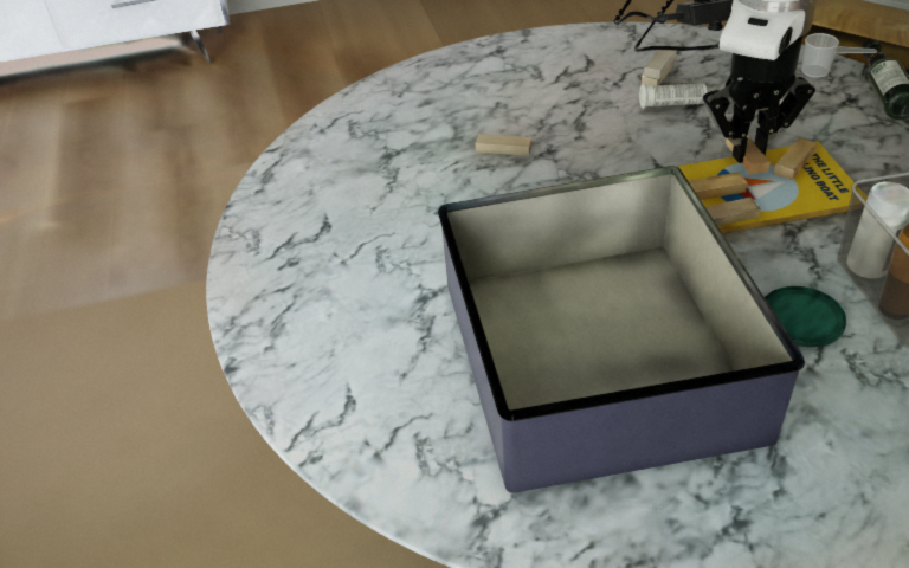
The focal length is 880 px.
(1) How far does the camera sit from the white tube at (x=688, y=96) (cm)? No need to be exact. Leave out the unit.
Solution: 126
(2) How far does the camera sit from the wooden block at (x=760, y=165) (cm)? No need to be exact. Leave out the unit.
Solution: 111
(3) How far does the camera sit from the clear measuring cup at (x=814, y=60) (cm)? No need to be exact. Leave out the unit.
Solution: 130
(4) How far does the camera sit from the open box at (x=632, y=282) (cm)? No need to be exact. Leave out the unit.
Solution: 100
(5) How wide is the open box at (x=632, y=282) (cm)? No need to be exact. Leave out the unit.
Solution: 28
